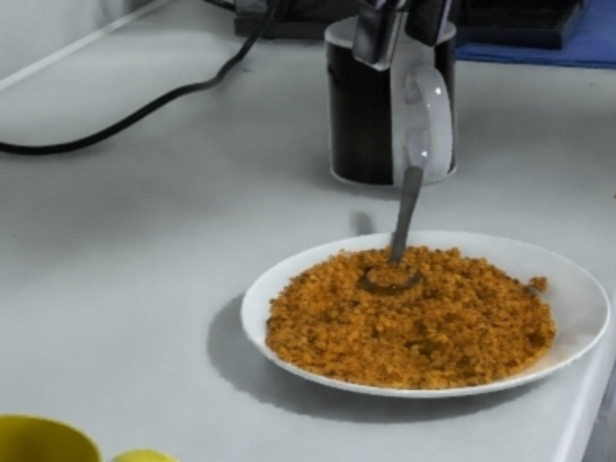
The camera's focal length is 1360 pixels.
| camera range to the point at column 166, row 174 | 957 mm |
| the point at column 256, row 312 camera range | 709 mm |
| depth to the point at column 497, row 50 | 1196 mm |
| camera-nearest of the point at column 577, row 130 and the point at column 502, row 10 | the point at column 577, row 130 |
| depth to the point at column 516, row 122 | 1026 mm |
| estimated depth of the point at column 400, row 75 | 877 mm |
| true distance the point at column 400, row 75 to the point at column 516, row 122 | 178 mm |
